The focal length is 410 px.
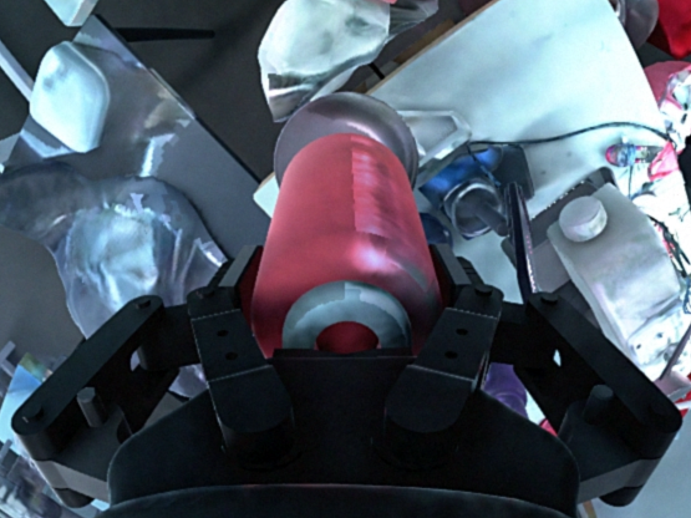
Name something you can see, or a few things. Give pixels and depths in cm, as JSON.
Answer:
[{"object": "black phone", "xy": [526, 278], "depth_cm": 27.4}, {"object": "pale rounded case", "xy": [67, 97], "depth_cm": 53.1}]

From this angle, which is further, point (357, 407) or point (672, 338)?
point (672, 338)

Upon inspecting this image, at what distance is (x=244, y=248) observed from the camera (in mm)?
146

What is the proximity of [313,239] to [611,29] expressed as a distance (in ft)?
1.744

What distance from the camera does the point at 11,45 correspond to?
1.003 meters

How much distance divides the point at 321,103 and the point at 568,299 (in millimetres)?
438

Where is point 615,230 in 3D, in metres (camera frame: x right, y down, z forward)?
(0.319, -0.035, 0.412)

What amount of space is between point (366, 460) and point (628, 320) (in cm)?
44.2

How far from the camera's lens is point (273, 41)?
0.248 m

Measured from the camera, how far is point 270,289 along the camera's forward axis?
10.9cm

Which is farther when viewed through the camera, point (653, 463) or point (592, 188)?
point (592, 188)

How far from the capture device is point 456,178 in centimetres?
45.9

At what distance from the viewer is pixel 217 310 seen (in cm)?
10.3

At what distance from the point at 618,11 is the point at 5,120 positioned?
1.875 metres

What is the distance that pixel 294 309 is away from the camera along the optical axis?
0.345ft

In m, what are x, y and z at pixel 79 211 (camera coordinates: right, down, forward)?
(-0.497, -0.091, 0.651)

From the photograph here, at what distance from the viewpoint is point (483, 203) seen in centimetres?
45.3

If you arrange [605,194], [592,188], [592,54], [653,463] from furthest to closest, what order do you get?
[592,188], [605,194], [592,54], [653,463]
